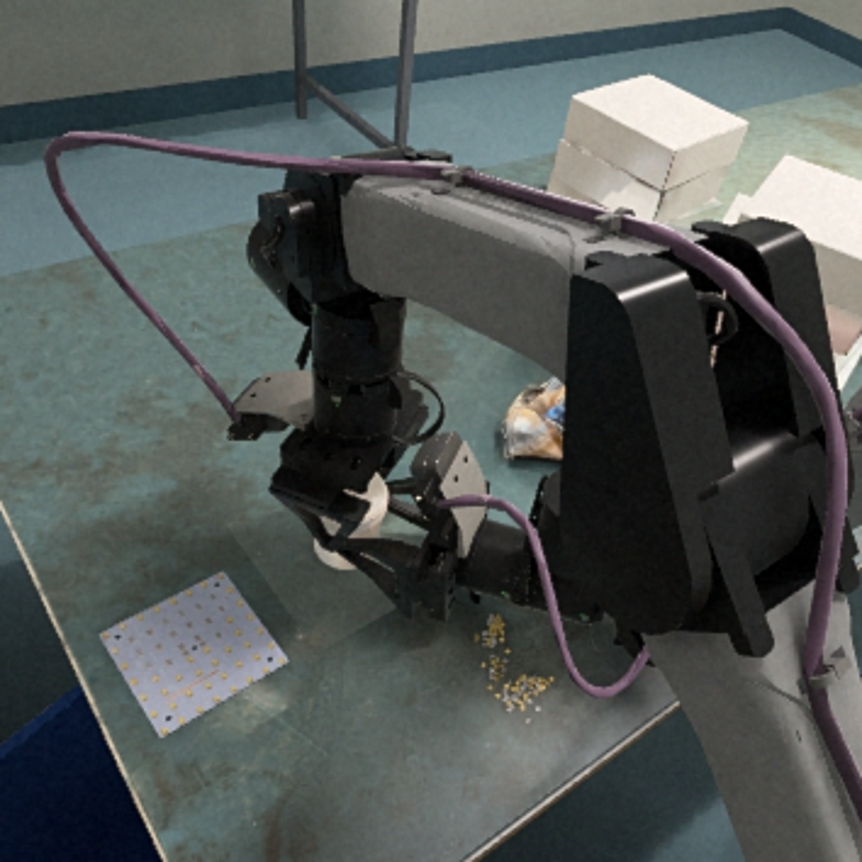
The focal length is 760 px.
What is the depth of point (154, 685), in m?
0.538
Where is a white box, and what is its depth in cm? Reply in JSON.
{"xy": [571, 164], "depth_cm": 98.8}
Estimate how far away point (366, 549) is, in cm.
56.6
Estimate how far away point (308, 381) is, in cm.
54.4
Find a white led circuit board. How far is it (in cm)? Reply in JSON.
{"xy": [164, 653], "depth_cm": 55.4}
